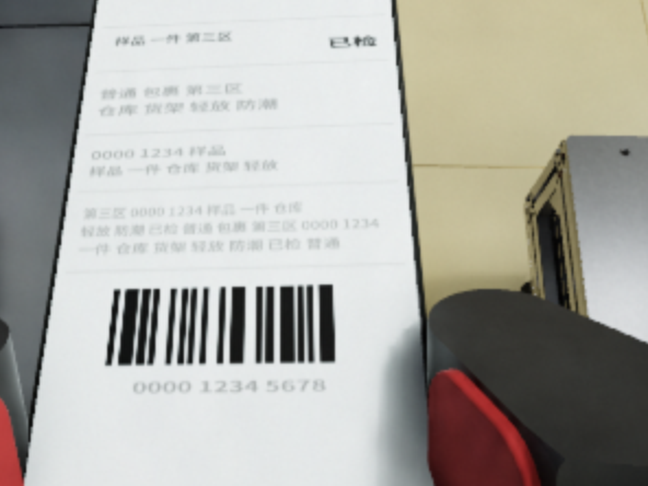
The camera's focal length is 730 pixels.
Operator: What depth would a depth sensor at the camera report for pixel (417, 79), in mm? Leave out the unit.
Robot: 1278
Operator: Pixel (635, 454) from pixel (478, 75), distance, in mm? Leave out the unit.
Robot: 1248
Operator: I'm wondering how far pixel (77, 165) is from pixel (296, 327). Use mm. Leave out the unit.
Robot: 63
